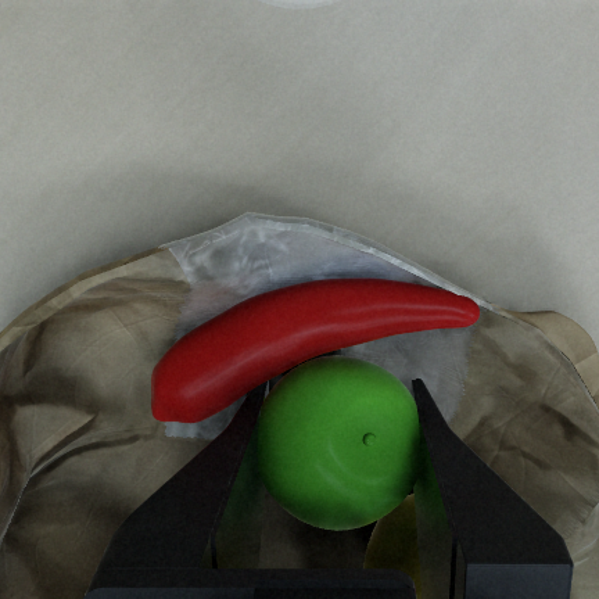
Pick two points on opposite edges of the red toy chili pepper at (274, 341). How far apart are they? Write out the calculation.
Physical size ≈ 7.6 cm
Edges: (151, 385), (429, 286)
Size in the image = √((429 − 151)² + (385 − 286)²) = 295 px
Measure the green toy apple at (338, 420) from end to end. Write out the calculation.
Physical size ≈ 4.3 cm
Edges: (338, 354), (338, 529)
Size in the image = 529 − 354 = 175 px
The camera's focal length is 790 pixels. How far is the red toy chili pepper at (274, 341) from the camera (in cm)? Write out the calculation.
Distance from the camera = focal length × physical size / size in the image = 790 × 7.6 / 295 = 20.4 cm
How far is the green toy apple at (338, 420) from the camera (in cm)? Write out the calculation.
Distance from the camera = focal length × physical size / size in the image = 790 × 4.3 / 175 = 19.4 cm
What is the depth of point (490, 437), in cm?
23.1
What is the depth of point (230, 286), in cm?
19.3
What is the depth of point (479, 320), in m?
0.209
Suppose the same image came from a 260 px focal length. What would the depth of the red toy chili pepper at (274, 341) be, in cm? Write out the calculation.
Distance from the camera = focal length × physical size / size in the image = 260 × 7.6 / 295 = 6.7 cm
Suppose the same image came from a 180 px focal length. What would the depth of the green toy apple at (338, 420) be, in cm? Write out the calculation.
Distance from the camera = focal length × physical size / size in the image = 180 × 4.3 / 175 = 4.4 cm
